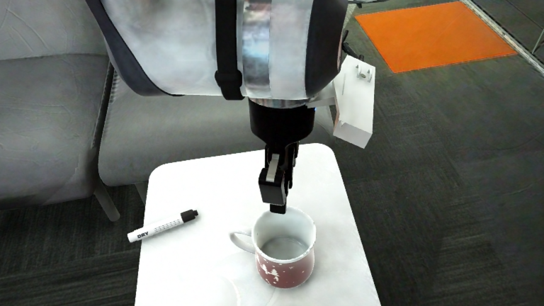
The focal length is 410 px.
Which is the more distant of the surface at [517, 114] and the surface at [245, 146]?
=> surface at [517, 114]
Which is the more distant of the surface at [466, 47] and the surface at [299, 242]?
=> surface at [466, 47]
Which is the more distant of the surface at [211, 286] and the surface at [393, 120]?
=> surface at [393, 120]
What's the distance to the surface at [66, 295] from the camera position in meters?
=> 1.30
